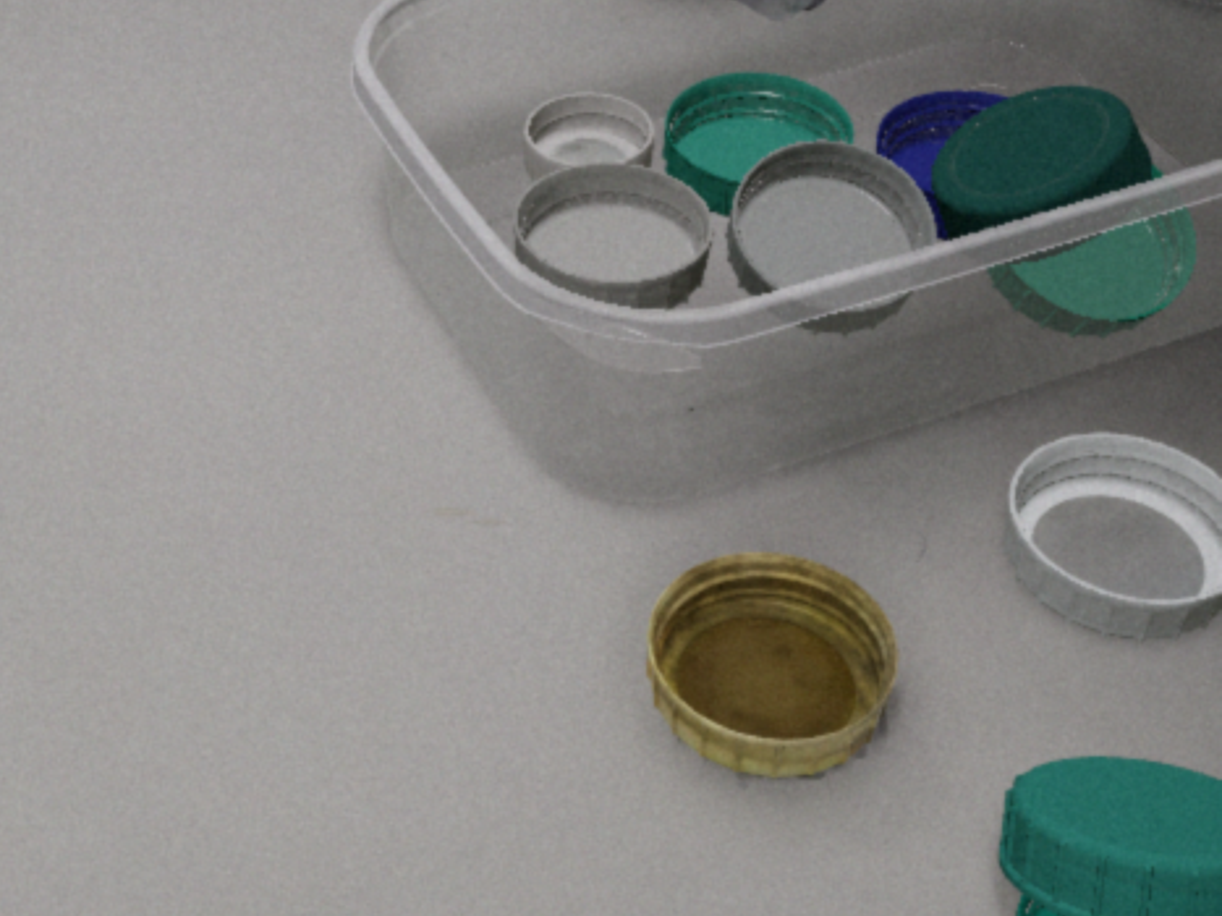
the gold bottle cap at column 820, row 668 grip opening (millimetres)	41
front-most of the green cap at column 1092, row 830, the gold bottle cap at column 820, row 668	green cap
